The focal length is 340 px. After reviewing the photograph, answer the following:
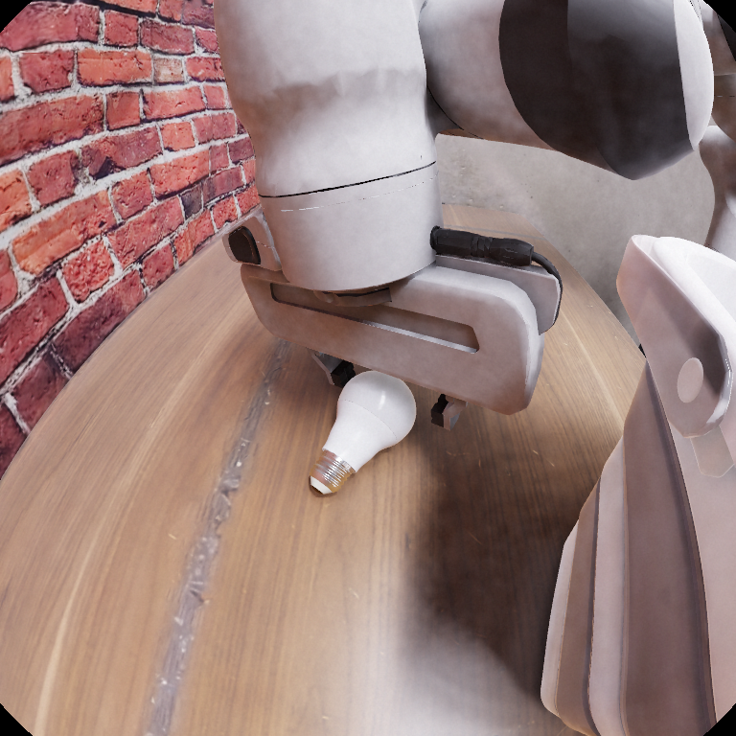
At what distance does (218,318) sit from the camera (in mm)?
409

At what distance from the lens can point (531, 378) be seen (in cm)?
14.9

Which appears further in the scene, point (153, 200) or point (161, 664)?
point (153, 200)

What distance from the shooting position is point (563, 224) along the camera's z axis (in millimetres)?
861

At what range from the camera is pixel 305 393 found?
31.1cm

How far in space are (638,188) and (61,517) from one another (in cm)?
140.4

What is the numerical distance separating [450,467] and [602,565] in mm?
151

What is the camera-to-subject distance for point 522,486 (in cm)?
23.6

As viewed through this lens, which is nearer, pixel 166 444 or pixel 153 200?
pixel 166 444

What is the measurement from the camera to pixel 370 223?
126 millimetres

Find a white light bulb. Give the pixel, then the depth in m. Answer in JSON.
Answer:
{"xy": [378, 427], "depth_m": 0.229}

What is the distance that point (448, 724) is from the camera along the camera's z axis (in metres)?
0.112

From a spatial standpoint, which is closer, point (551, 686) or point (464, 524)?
point (551, 686)

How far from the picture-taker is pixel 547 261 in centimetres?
12.2

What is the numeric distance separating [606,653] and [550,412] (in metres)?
0.245

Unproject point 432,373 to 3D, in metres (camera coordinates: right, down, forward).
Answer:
(0.035, 0.003, 0.183)

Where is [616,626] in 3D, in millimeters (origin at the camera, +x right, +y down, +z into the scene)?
(89, 93, 75)

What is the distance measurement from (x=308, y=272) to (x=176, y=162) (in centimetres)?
56.5
